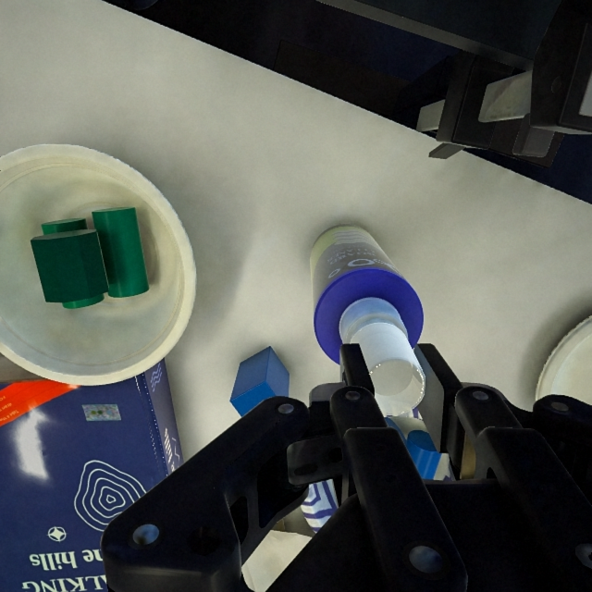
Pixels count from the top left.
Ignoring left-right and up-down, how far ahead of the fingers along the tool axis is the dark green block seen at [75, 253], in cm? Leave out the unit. 11.9
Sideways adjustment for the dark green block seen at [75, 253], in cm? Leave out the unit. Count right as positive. -16.9
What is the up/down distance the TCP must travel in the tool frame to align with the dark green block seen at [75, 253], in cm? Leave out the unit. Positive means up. 1.7
